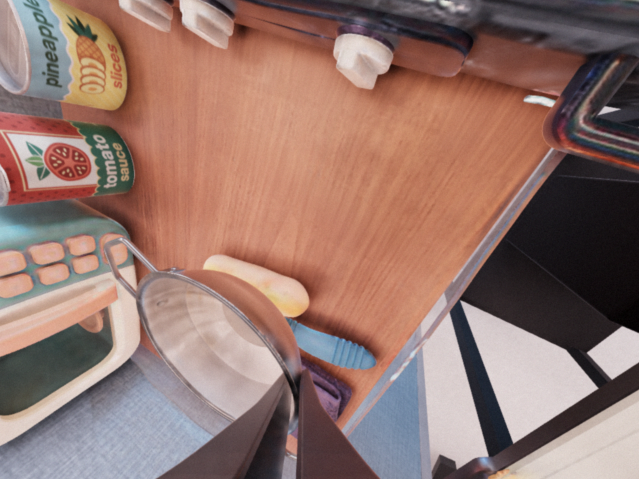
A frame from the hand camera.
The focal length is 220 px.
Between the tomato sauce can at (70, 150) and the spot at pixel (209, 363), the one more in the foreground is the spot at pixel (209, 363).
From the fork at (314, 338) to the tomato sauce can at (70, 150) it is 10 inches.
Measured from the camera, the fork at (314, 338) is 7 inches away.
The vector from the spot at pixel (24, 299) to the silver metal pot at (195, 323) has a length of 7 inches.
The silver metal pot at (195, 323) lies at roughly 5 inches from the camera.
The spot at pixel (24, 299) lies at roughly 7 inches from the camera.
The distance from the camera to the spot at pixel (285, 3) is 4 inches.
